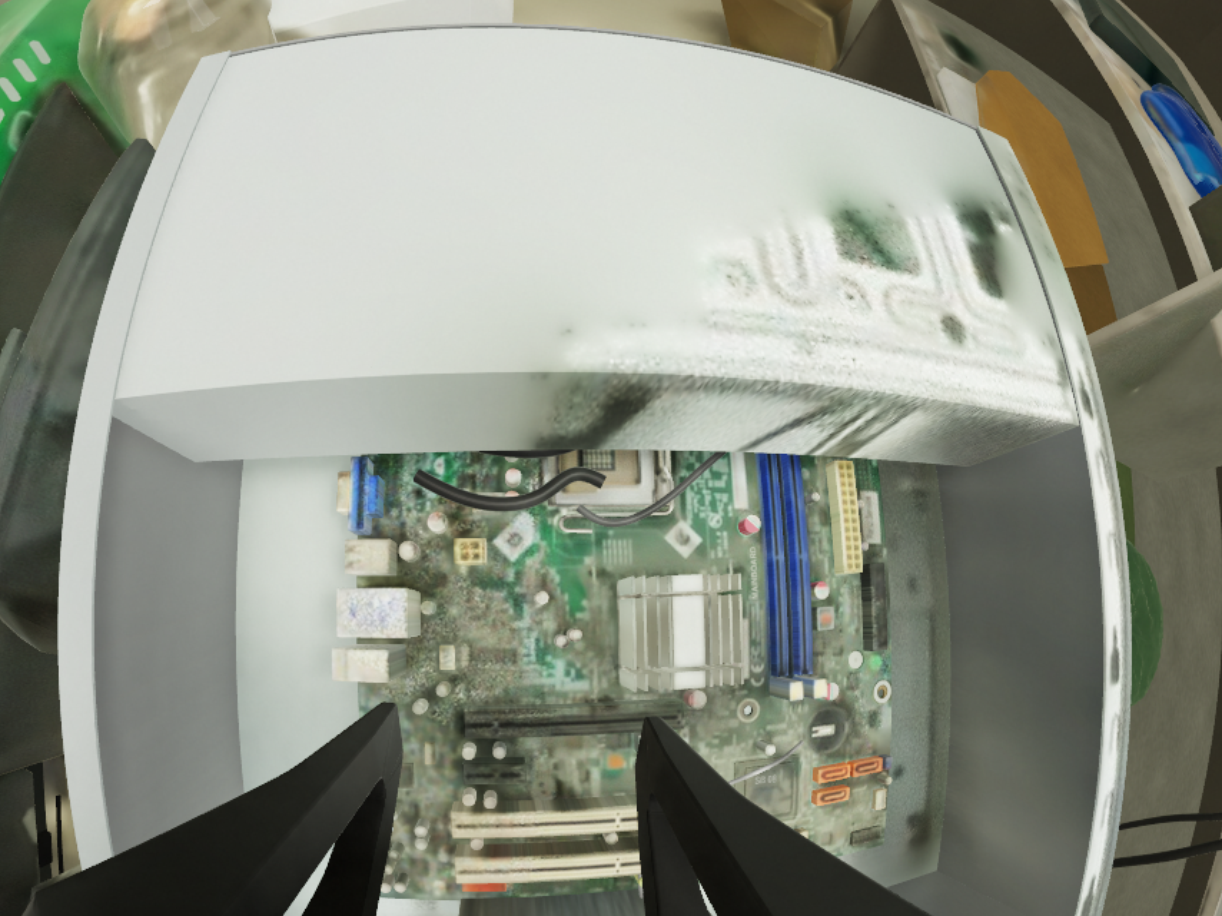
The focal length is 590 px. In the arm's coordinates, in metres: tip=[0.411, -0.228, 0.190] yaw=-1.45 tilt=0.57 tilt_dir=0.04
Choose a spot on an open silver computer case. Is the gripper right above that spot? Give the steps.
Open silver computer case: pixel (432, 288)
Going straight down, the gripper lands at: (511, 674)
Error right in the image ~ -0.027 m
Error up in the image ~ 0.103 m
Image right, in the arm's axes = (cos(yaw), sin(yaw)) = (cos(-1.45), sin(-1.45)) = (0.121, -0.993)
Image up, in the arm's axes = (-sin(yaw), cos(yaw)) = (0.993, 0.121)
Move = error right * image right + error up * image up = -0.027 * (0.121, -0.993) + 0.103 * (0.993, 0.121) = (0.099, 0.039) m
Target = tip + move = (0.411, -0.228) + (0.099, 0.039) = (0.510, -0.189) m
Distance to move = sqrt(0.099**2 + 0.039**2) = 0.106 m
Lined up (within 0.02 m)? 0.106 >= 0.02, so no
